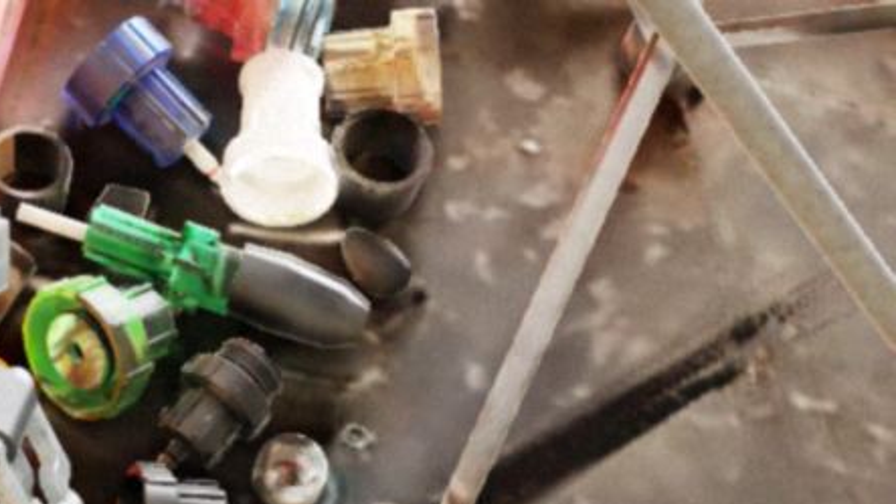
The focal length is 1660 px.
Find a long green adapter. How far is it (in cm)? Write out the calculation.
Location: (122, 243)
Edge pixels: (18, 209), (363, 325)
Size in the image = √((363 − 18)² + (325 − 209)²) = 364 px
True size ≈ 16.2 cm
Distance from the camera = focal length × true size / size in the image = 1660 × 16.2 / 364 = 73.9 cm
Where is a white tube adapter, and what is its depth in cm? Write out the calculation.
Location: (286, 136)
Edge pixels: (279, 51), (279, 226)
Size in the image = 226 − 51 = 175 px
True size ≈ 8.2 cm
Distance from the camera = focal length × true size / size in the image = 1660 × 8.2 / 175 = 77.8 cm
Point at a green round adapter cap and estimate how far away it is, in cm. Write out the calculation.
Location: (108, 332)
Edge pixels: (53, 400), (126, 283)
Size in the image = √((126 − 53)² + (400 − 283)²) = 138 px
True size ≈ 6.1 cm
Distance from the camera = focal length × true size / size in the image = 1660 × 6.1 / 138 = 73.4 cm
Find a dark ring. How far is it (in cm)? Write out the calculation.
Location: (35, 154)
Edge pixels: (26, 125), (26, 230)
Size in the image = 230 − 125 = 105 px
True size ≈ 4.8 cm
Distance from the camera = focal length × true size / size in the image = 1660 × 4.8 / 105 = 75.9 cm
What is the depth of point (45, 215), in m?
0.737
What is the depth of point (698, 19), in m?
0.411
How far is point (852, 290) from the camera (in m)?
0.461
